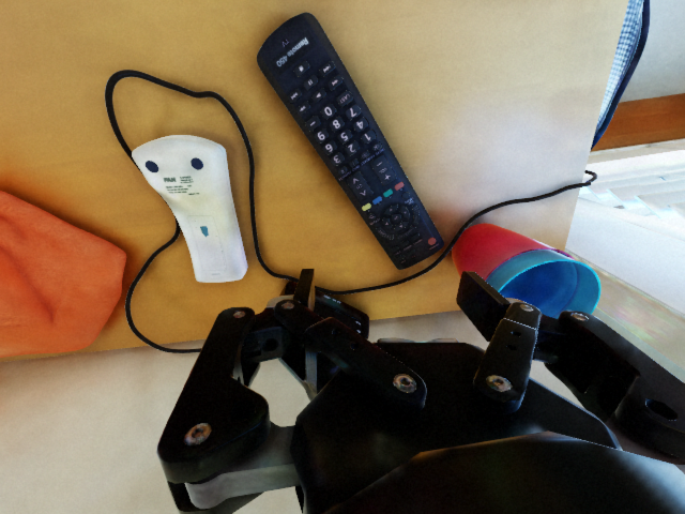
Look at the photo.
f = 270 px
Compute the depth of the surface at (478, 183) in camera coordinates. (Unit: inches) Digits only.
9.9

Any idea how far the red cup at (471, 254) is from the white fan remote control at (184, 161)? (Unit: inches) Digits only.
9.4

Tell me the distance from the viewpoint to the black remote control at (294, 46). (Unit: inches) Digits only.
7.3

Along the viewing direction, how far away is the red cup at (471, 254)? (Unit: inches) Digits only.
9.1

Is it the case that the black cable at (109, 104) is closer to the camera than the surface at (491, 481)? Answer yes or no.
no

Estimate the distance that separates the black cable at (109, 104) and the black remote control at (294, 46). (Unit: inches) Digits only.
5.3

Judging from the image, how far is the surface at (131, 225) from the surface at (478, 183)? (Unit: inches) Digits only.
13.3

